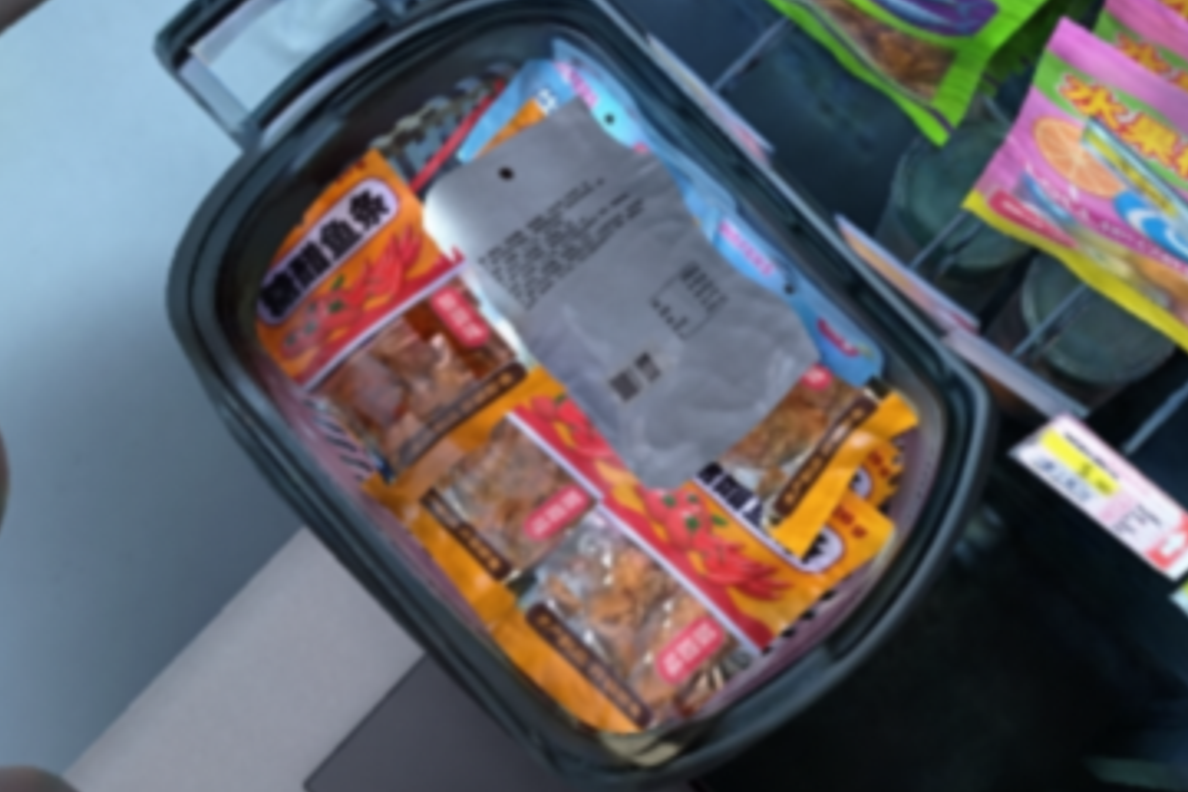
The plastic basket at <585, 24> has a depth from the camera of 1.190 m.
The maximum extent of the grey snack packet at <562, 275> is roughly 0.265 m.
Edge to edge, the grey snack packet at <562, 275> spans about 0.143 m.
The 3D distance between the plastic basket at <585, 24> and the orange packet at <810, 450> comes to 0.313 m.
